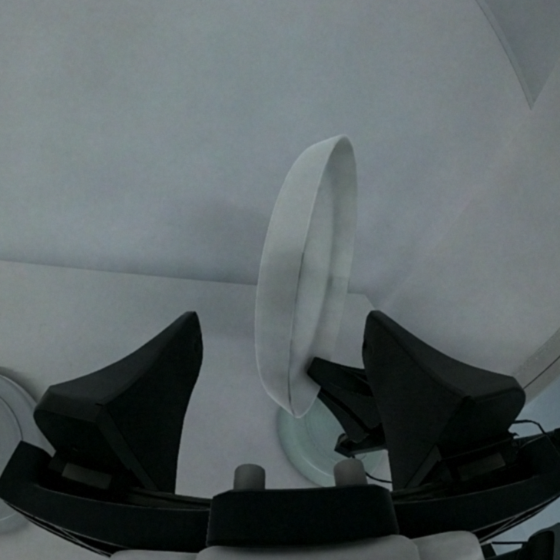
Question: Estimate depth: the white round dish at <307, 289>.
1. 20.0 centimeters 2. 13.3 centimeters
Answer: 1. 20.0 centimeters

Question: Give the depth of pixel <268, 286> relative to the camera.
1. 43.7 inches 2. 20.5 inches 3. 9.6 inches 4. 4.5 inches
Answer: 4. 4.5 inches

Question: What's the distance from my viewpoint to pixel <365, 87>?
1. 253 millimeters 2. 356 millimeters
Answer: 2. 356 millimeters

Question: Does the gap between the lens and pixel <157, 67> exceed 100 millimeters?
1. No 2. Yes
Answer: 2. Yes

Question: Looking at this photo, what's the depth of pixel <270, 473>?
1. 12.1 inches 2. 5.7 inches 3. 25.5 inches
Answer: 1. 12.1 inches

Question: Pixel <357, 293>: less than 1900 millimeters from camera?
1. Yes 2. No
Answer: 1. Yes

